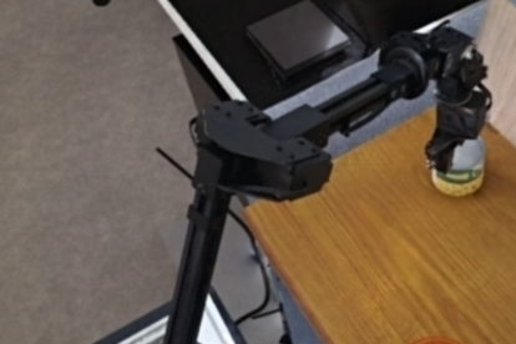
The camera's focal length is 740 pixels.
i wonder if the dark grey square box seen at (x=298, y=55) is wider than 20 cm
True or false? Answer: false
Estimate the distance from the camera to the dark grey square box seen at (x=298, y=55). Answer: Estimated at 108.2 cm.
Range to the corn can seen at (x=473, y=178)? Answer: It's about 91.3 cm away.
Estimate the distance that separates the dark grey square box seen at (x=298, y=55) and the corn can seen at (x=473, y=178). Answer: Looks like 33.2 cm.
